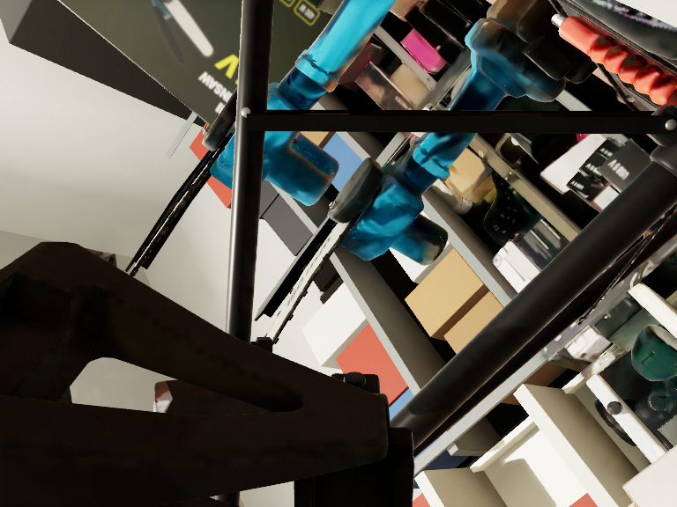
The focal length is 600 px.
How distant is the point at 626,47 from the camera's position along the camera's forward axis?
348 millimetres

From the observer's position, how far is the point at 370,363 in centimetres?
196.6

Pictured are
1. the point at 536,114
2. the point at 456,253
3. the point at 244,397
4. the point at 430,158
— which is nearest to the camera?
the point at 244,397

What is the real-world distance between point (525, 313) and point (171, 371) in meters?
0.232

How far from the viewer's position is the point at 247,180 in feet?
1.017

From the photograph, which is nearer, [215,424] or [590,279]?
[215,424]

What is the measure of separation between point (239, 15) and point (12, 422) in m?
0.762

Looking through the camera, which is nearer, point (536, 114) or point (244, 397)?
point (244, 397)

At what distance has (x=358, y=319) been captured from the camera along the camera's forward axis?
2.047 meters

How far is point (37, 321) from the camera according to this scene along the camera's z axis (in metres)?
0.111

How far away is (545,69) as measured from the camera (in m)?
0.453

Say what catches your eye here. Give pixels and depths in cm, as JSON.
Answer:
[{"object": "black ring light stand", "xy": [616, 231], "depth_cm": 29.1}]

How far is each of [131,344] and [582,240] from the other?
244mm

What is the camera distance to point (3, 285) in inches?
4.23

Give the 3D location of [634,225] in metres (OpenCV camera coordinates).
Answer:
(0.142, -0.013, 0.288)

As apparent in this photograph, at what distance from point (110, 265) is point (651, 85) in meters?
0.314

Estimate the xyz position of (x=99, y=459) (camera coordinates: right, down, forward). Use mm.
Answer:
(-33, 28, 82)

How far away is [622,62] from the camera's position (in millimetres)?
342
